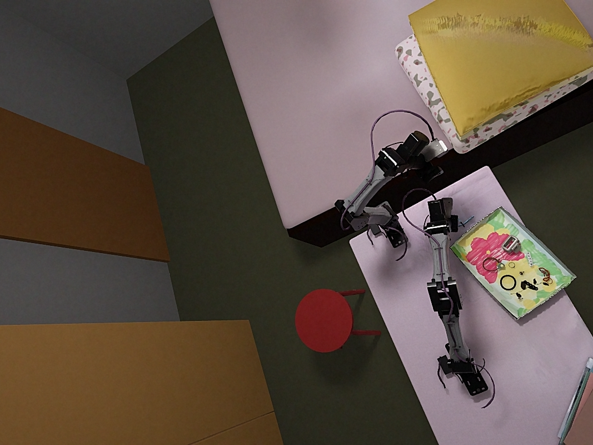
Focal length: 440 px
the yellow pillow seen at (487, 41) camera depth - 1.83 m
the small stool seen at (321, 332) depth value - 2.26 m
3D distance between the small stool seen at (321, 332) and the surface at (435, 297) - 0.96 m
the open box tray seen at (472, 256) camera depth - 1.73 m
